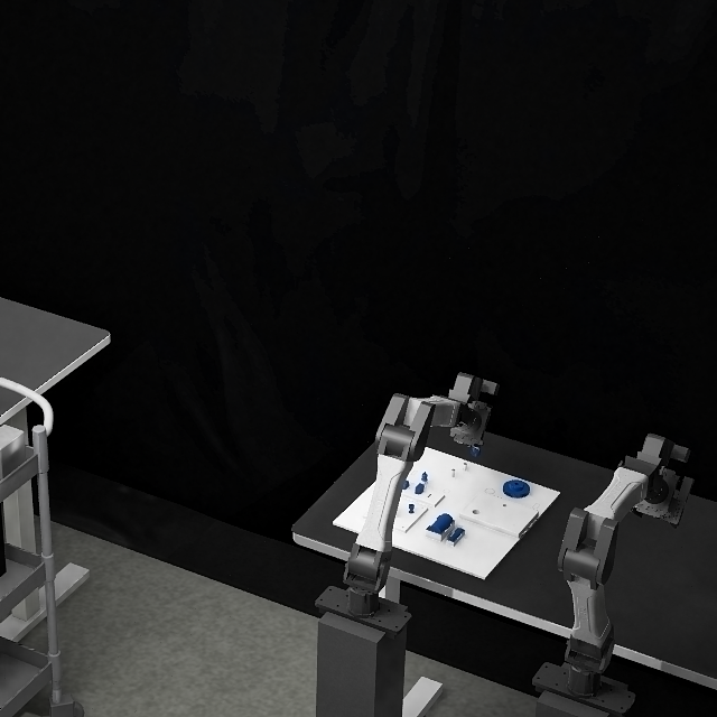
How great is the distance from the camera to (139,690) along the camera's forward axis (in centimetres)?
517.8

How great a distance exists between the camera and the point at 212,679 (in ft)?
17.146

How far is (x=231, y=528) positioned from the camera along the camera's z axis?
579.1 cm

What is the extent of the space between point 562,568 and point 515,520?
70.6 centimetres

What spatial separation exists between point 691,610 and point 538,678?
1.398 ft

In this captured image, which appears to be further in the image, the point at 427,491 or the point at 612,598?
the point at 427,491

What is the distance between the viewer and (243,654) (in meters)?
5.319

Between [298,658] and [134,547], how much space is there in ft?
2.230

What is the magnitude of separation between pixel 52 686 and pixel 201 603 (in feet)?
2.145

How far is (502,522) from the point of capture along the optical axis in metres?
4.355

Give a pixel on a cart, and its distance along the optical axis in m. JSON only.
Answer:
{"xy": [19, 582], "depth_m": 4.762}

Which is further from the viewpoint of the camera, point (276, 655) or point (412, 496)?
point (276, 655)

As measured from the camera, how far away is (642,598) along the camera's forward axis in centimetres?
416.3

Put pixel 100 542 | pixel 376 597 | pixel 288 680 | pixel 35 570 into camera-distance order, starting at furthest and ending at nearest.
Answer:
pixel 100 542 → pixel 288 680 → pixel 35 570 → pixel 376 597

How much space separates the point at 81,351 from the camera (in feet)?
16.566

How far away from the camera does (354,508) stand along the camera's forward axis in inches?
173.67

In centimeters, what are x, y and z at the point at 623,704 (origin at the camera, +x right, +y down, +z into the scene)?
(52.4, 68.4, 384.7)

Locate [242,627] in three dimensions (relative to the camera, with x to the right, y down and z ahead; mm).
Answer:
(-323, 751, 5419)
